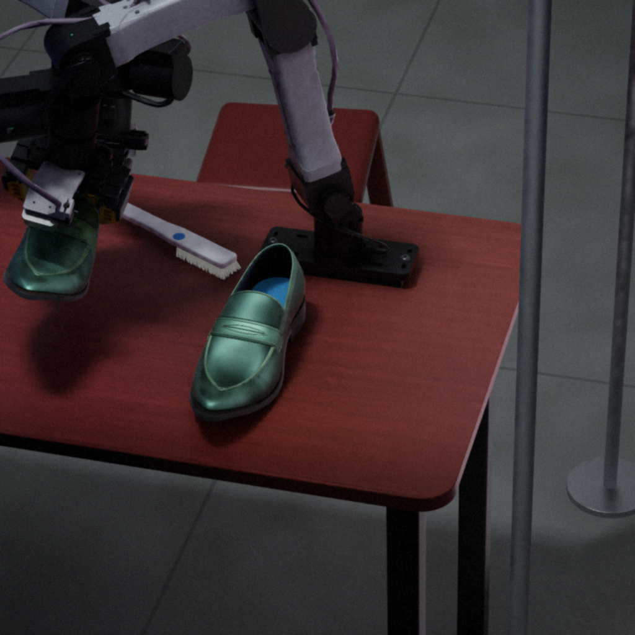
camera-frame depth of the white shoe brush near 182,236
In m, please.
3.05
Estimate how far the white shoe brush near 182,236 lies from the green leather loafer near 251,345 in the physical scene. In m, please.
0.31
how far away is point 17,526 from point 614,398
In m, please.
0.97
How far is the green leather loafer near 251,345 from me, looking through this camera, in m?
2.80
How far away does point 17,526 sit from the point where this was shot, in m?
3.76
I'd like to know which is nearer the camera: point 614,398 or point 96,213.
point 96,213
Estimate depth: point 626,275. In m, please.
3.52
